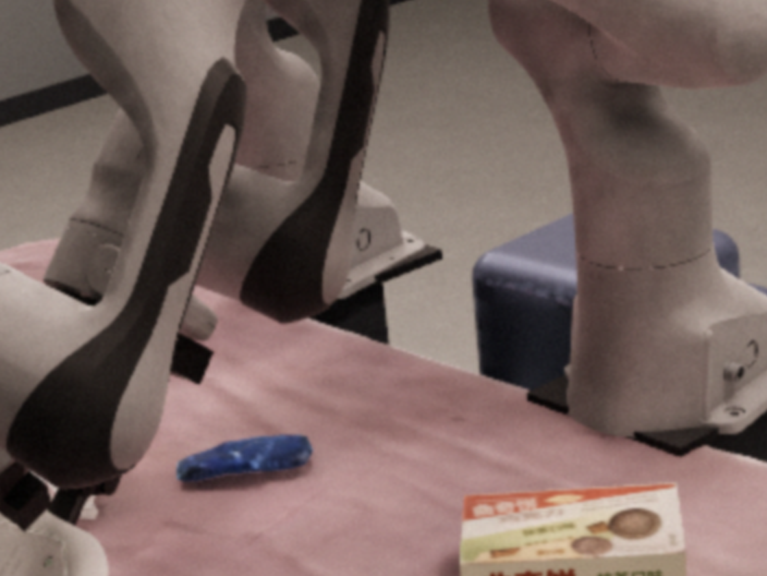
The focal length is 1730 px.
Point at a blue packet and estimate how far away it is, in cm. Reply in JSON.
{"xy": [297, 454], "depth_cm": 141.6}
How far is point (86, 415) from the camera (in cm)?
94.1
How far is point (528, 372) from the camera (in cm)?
174.8
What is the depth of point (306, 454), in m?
1.419
